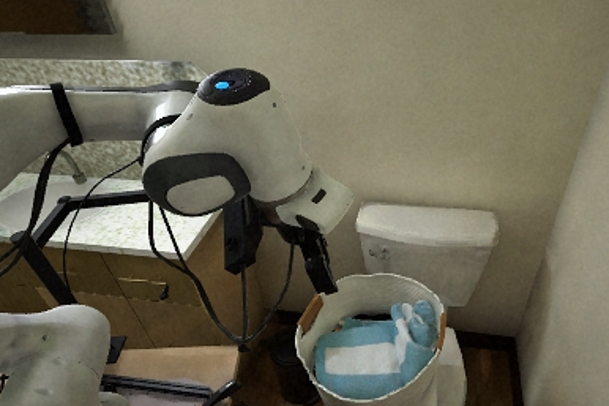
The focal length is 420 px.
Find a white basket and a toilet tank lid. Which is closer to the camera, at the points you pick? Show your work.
White basket: at (418, 397), depth ~ 110.9 cm
Toilet tank lid: at (469, 221), depth ~ 144.4 cm
Compare the depths: 110.9 < 144.4
Closer: white basket
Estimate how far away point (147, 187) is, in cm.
44.4
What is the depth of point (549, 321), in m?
1.444
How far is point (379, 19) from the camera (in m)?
1.169
